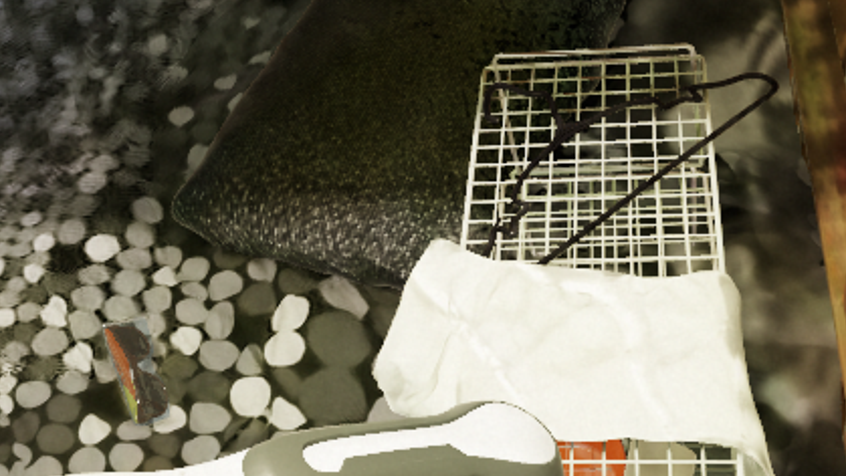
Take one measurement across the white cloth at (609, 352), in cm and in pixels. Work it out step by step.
Real size ~ 33.1 cm
Opposite edges: (397, 311), (749, 380)
Size in pixels = sqrt((749 - 397)**2 + (380 - 311)**2) = 359 px
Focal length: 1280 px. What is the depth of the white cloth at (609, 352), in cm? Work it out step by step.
Depth = focal length * real size / size in pixels = 1280 * 33.1 / 359 = 118.0 cm
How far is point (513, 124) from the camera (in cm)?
174.7
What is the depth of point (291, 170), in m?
1.692
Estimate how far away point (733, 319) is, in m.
1.121
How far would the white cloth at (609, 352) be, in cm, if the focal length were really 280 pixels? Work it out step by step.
Depth = focal length * real size / size in pixels = 280 * 33.1 / 359 = 25.8 cm
